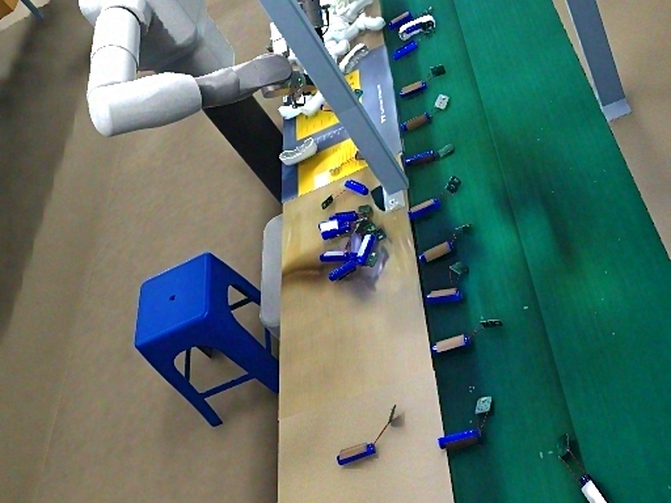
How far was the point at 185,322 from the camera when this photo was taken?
7.245 feet

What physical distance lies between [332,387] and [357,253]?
0.302 metres

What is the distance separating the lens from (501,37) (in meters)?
1.808

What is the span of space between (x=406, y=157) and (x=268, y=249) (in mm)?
929

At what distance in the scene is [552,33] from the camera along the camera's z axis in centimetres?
172.4

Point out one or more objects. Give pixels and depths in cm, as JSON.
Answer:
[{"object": "piled battery", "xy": [366, 252], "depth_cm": 155.2}, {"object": "stool", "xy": [184, 288], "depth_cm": 231.2}, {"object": "blue battery", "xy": [425, 207], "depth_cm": 154.8}, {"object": "grey metal post", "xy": [334, 93], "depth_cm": 144.5}]

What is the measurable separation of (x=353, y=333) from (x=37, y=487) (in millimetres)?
1879

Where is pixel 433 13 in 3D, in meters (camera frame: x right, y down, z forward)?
(0.261, -0.637, 2.015)

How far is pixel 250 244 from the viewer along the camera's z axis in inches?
119.42

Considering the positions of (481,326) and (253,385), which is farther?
(253,385)

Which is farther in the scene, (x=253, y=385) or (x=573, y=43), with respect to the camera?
(x=253, y=385)

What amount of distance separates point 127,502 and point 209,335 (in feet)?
2.383

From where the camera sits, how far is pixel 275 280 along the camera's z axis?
7.914ft

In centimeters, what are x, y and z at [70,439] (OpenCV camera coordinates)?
(-100.5, 71.2, 285.1)

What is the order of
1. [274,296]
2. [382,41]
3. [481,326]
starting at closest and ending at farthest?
[481,326], [382,41], [274,296]

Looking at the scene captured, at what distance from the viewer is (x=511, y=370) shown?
1.251m

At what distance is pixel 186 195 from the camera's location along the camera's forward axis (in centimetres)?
348.7

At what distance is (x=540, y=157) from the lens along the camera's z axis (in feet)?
4.949
